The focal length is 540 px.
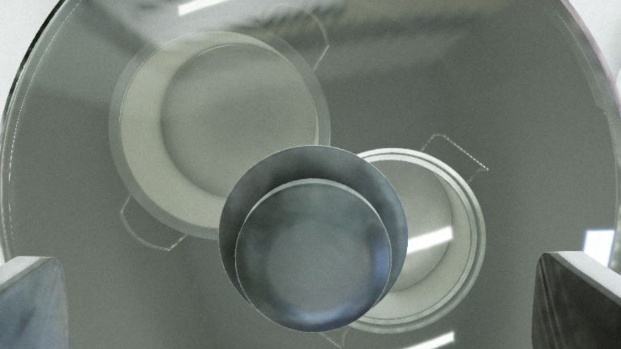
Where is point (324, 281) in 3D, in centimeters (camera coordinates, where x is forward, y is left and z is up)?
(15.7, -0.4, -3.1)

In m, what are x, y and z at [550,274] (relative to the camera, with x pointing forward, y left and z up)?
(0.091, -0.041, -0.017)

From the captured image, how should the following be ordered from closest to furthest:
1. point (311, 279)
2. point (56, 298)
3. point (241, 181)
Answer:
point (56, 298)
point (311, 279)
point (241, 181)

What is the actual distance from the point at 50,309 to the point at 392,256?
0.377ft

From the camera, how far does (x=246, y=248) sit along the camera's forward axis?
15.8 centimetres

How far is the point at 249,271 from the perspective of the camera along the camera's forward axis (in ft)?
0.521

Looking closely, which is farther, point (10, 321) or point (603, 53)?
point (603, 53)

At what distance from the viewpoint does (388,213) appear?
0.586 ft

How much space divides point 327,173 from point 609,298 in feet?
0.358

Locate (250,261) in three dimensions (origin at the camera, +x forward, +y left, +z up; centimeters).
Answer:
(15.8, 1.8, -2.6)

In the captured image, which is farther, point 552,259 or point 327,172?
point 327,172

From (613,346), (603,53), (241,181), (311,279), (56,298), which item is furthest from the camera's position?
(603,53)

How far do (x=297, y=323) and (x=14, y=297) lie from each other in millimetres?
94

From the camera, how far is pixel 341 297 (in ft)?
0.519

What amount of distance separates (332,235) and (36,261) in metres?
0.083

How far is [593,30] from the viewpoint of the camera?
0.988ft

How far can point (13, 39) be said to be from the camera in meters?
0.300

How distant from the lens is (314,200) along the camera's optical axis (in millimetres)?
155

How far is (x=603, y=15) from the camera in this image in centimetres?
30.0

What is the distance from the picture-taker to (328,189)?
0.156m

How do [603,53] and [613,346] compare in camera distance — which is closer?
[613,346]
